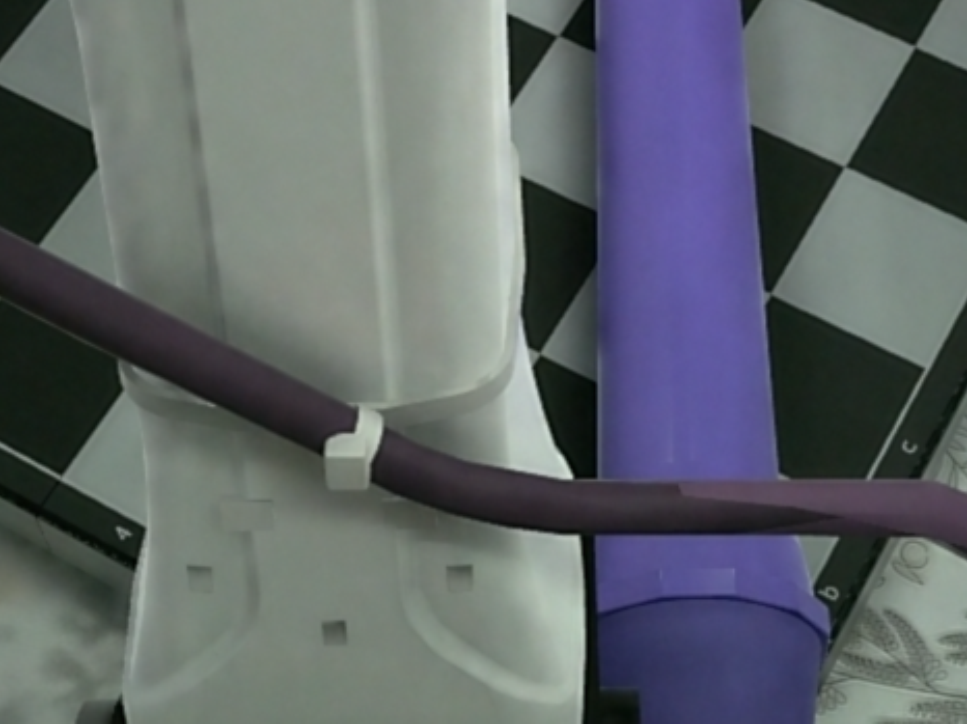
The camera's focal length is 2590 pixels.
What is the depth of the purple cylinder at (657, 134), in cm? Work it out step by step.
Actual span ≈ 3.2 cm
Endpoints: (597, 135), (750, 134)
Span in the image = √((750 − 597)² + (135 − 134)²) = 153 px
Depth = focal length × actual span / span in the image = 2590 × 3.2 / 153 = 54.2 cm
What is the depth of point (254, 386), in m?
0.297
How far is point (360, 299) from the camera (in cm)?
30.1
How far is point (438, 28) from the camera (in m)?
0.280
